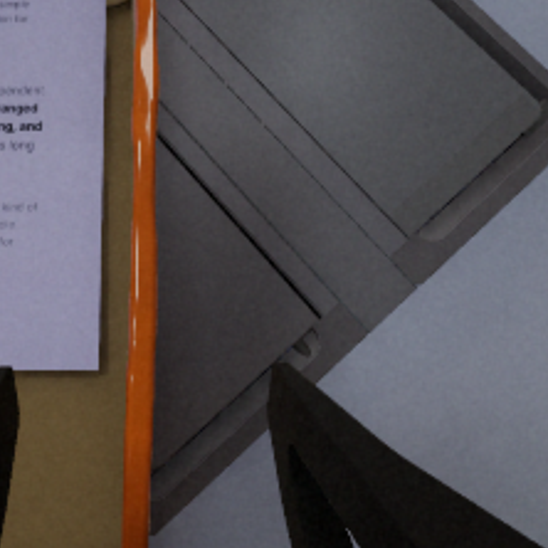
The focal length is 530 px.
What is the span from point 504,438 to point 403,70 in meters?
0.187

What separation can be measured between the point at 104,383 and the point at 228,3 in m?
0.208

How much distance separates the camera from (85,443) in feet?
0.749

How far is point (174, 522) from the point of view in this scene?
0.250 m

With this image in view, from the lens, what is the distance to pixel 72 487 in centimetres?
22.7

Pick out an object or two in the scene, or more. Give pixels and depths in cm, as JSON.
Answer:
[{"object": "grey cable hatch panel", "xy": [351, 272], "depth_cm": 27.9}]

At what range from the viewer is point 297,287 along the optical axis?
0.892 ft

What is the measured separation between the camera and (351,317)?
277 millimetres

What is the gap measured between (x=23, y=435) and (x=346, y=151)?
0.678 feet

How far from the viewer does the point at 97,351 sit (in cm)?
22.4

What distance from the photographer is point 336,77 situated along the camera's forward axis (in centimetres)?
28.6

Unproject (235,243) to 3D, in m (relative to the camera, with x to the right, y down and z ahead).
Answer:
(-0.021, -0.017, 0.264)

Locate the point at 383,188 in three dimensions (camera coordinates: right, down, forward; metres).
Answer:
(0.052, -0.046, 0.286)

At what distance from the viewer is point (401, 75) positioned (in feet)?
0.967
